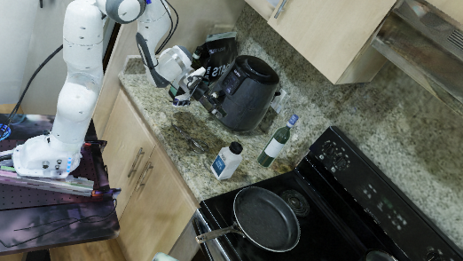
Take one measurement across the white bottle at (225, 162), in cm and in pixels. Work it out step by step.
True size ≈ 17.8 cm
Edge pixels: (216, 177), (239, 143)
Size in pixels = sqrt((239 - 216)^2 + (177 - 143)^2) = 41 px
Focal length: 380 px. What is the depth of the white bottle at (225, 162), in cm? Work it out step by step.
Depth = focal length * true size / size in pixels = 380 * 17.8 / 41 = 165.0 cm
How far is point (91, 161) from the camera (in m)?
1.516
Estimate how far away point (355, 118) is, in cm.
165.7
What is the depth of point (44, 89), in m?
2.192
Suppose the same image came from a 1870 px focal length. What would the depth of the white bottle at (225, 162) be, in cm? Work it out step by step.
Depth = focal length * true size / size in pixels = 1870 * 17.8 / 41 = 811.9 cm
